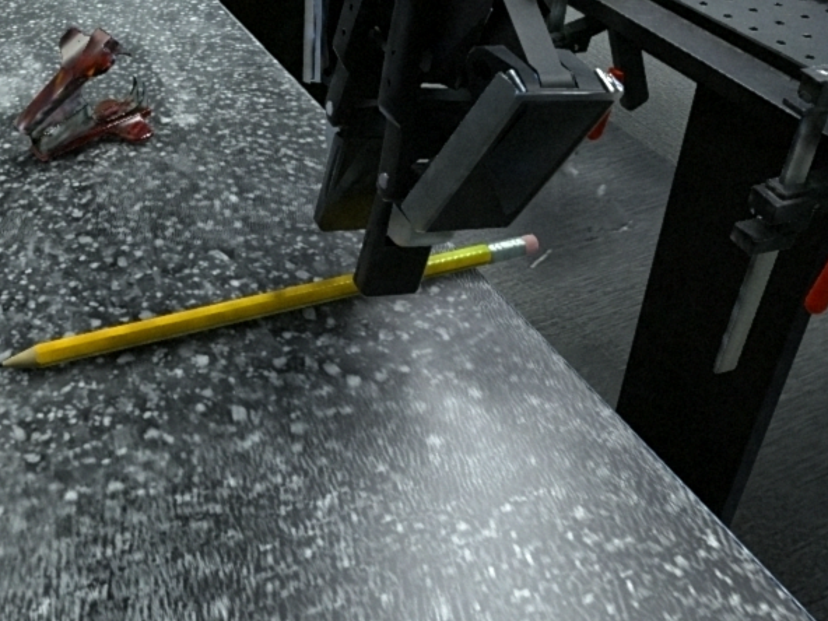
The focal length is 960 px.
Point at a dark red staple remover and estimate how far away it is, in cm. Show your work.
Pixel: (58, 109)
Edges: (65, 30), (87, 141)
Size in the image = sqrt((87 - 65)^2 + (141 - 30)^2) = 113 px
Physical size ≈ 4.8 cm
Distance from the camera = focal length * physical size / size in the image = 960 * 4.8 / 113 = 40.8 cm
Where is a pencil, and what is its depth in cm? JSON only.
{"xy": [153, 332], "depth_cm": 31.0}
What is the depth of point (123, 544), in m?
0.252
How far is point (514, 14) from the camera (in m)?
0.236
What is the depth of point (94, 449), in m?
0.278
